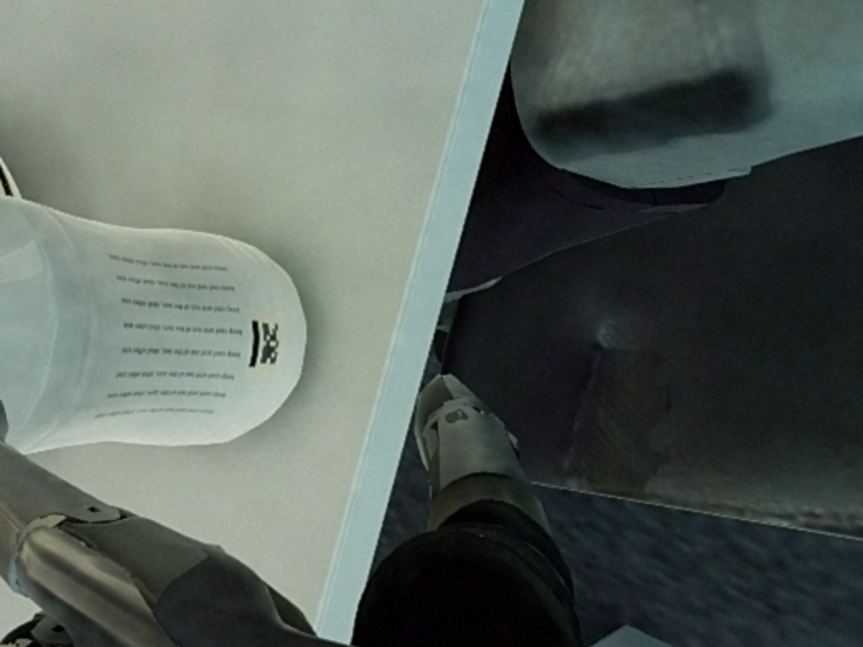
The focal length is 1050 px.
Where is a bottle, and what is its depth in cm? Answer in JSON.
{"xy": [104, 305], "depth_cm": 24.8}
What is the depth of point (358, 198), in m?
0.322
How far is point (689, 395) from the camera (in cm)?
47.9
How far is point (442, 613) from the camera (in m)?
0.169
